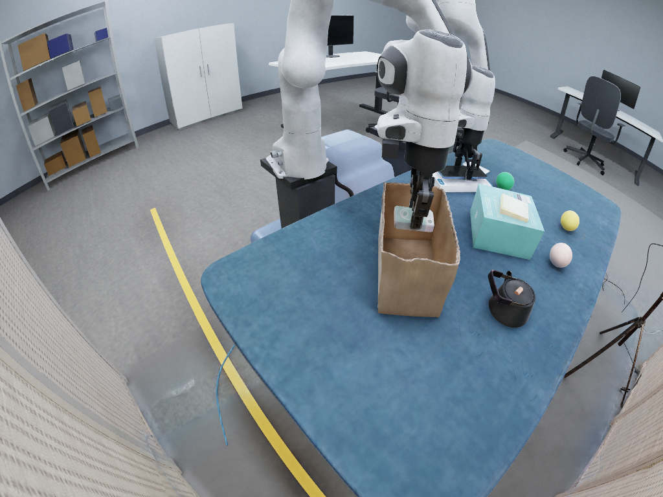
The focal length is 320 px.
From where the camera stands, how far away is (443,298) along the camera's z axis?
1.786 ft

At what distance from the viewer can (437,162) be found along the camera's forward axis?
0.486m

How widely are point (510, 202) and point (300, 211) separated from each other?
1.999 feet

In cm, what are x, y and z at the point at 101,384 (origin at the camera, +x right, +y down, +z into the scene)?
(-76.8, 45.2, 80.6)

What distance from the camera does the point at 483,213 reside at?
0.685 m

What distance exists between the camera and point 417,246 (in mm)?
735

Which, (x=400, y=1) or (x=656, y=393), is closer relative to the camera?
(x=400, y=1)

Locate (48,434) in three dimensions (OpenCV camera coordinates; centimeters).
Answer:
(-47.4, 31.2, 31.8)

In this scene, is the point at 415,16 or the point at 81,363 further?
the point at 81,363

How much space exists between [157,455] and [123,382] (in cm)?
42.6

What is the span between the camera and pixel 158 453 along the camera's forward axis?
2.781 ft

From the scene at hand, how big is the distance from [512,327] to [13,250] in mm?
1292

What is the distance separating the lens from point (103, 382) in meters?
0.834

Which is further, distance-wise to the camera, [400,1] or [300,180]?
[300,180]

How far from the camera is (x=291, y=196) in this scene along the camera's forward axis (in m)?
0.980

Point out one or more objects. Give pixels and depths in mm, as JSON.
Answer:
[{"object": "pink ball", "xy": [557, 256], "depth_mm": 653}, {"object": "thin dark stand", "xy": [638, 321], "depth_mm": 894}, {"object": "black kettle", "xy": [517, 319], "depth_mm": 545}]

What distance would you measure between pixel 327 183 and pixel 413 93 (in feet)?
1.883

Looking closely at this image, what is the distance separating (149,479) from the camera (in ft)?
1.912
